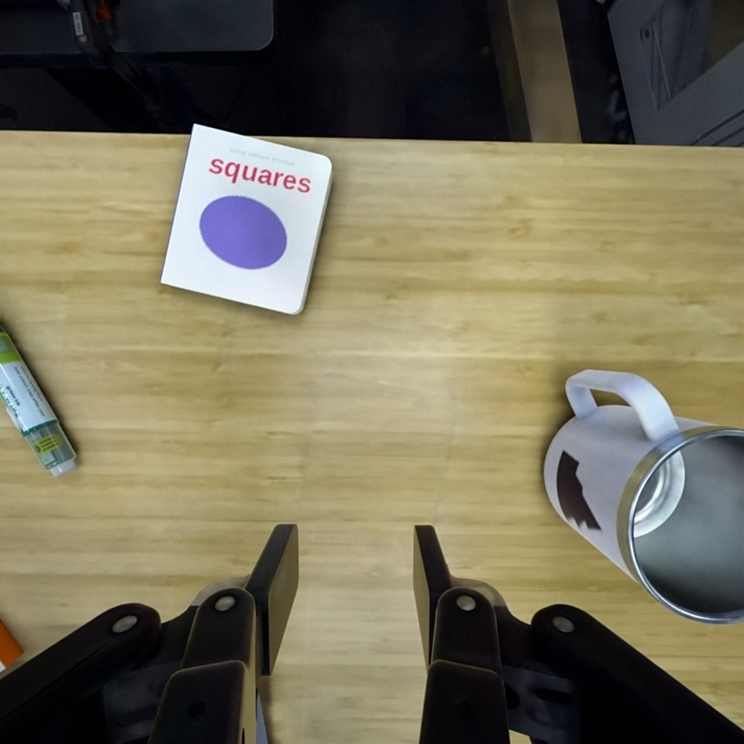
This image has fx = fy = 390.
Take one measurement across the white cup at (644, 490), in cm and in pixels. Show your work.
Actual size ≈ 9.4 cm
Edge pixels: (644, 378), (644, 588)
Apparent size = 588 - 378 = 210 px
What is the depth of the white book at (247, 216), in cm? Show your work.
Actual size ≈ 10.0 cm
Edge pixels: (229, 299), (265, 141)
Apparent size = √((265 - 229)² + (299 - 141)²) = 162 px
Distance from the camera = focal length × actual size / apparent size = 390 × 10.0 / 162 = 24.1 cm
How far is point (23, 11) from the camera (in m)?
0.404
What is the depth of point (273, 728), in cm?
27.4
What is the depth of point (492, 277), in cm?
25.9
